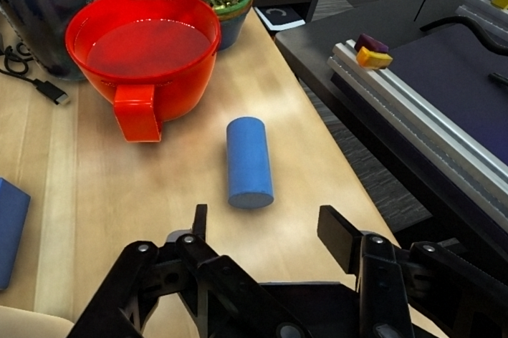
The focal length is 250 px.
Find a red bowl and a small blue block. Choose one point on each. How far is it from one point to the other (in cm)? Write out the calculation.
Red bowl: at (177, 51), depth ≈ 26.6 cm
Small blue block: at (247, 147), depth ≈ 21.7 cm
Difference in the image plane ≈ 12.1 cm
Depth difference = 26.6 - 21.7 = 4.9 cm
Straight-line distance = sqrt(difference in the image plane^2 + depth difference^2) = sqrt(12.1^2 + 4.9^2) = 13.1 cm
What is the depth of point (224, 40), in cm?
32.5
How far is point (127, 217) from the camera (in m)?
0.220
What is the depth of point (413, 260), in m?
0.108
